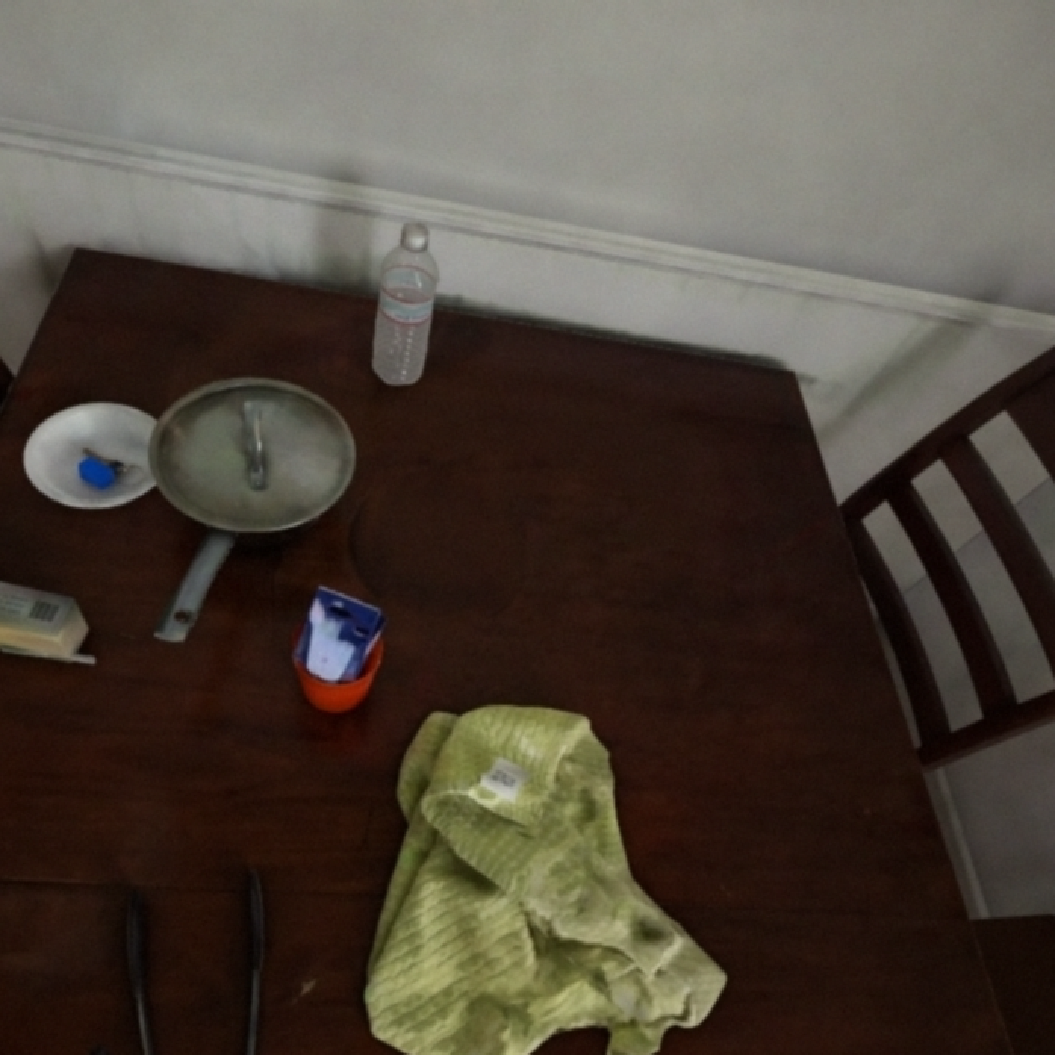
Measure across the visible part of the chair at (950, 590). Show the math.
Real span ≈ 45.6 cm
Edges: (950, 416), (950, 762)
Apparent span = 762 - 416 = 346 px
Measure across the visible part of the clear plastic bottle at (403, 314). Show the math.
Real span ≈ 5.9 cm
Edges: (378, 311), (431, 319)
Apparent span = √((431 - 378)² + (319 - 311)²) = 54 px
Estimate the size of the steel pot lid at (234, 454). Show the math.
Real span ≈ 19.4 cm
Edges: (148, 454), (355, 454)
Apparent span = 355 - 148 = 207 px
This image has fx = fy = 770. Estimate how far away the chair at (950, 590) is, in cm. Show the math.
Depth = focal length · real span / apparent span = 770 · 45.6 / 346 = 101.5 cm
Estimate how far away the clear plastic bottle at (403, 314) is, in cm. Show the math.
Depth = focal length · real span / apparent span = 770 · 5.9 / 54 = 84.1 cm
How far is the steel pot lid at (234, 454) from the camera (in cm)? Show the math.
Depth = focal length · real span / apparent span = 770 · 19.4 / 207 = 72.2 cm
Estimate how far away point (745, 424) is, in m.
1.035
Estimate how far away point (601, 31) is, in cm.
78.3
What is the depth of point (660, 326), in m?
1.081
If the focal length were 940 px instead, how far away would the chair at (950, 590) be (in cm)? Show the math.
Depth = focal length · real span / apparent span = 940 · 45.6 / 346 = 123.9 cm
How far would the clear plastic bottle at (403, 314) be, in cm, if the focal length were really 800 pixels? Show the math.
Depth = focal length · real span / apparent span = 800 · 5.9 / 54 = 87.4 cm
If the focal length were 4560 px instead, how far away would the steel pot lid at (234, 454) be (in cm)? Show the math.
Depth = focal length · real span / apparent span = 4560 · 19.4 / 207 = 427.4 cm
